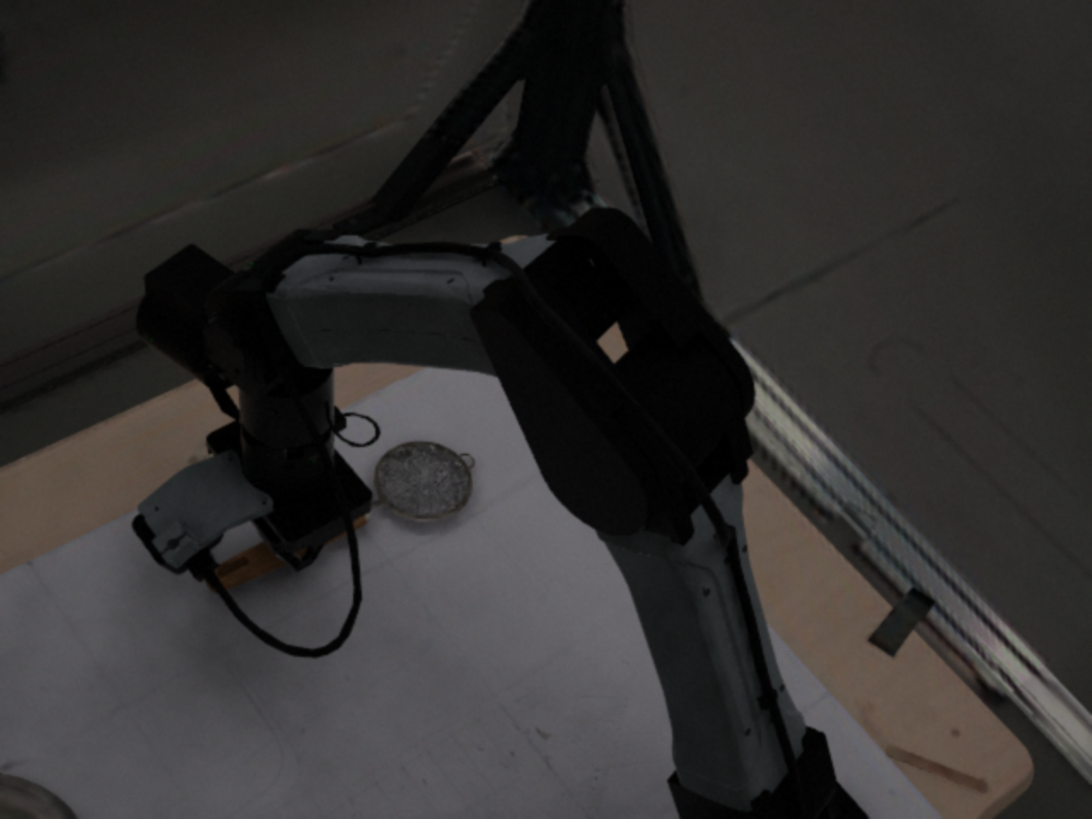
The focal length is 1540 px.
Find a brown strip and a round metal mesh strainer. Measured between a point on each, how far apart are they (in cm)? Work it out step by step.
Brown strip: pixel (920, 765), depth ≈ 105.7 cm
Round metal mesh strainer: pixel (464, 468), depth ≈ 112.1 cm
Gap across the image ≈ 37.5 cm
Depth gap = 112.1 − 105.7 = 6.4 cm
Total distance = √(gap across the image² + depth gap²) = √(37.5² + 6.4²) = 38.0 cm
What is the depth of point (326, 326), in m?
0.802
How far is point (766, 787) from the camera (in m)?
0.812
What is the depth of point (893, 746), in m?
1.062
